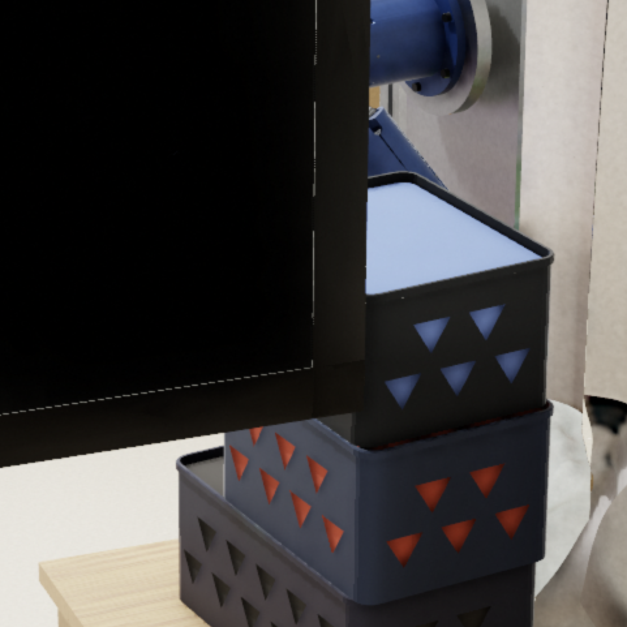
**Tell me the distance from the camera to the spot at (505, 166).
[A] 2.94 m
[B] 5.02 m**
[A]

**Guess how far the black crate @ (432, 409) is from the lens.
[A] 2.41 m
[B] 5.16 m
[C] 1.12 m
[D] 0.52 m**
[A]

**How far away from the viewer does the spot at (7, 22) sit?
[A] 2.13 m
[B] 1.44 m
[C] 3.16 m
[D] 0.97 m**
[A]

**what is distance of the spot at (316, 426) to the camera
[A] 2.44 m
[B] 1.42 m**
[A]

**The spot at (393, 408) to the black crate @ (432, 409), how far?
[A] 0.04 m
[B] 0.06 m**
[A]

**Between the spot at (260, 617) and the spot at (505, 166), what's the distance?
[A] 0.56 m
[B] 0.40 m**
[A]

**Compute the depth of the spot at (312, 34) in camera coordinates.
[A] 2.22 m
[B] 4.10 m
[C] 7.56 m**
[A]

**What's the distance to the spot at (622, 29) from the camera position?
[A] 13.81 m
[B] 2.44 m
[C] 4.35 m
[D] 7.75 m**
[B]

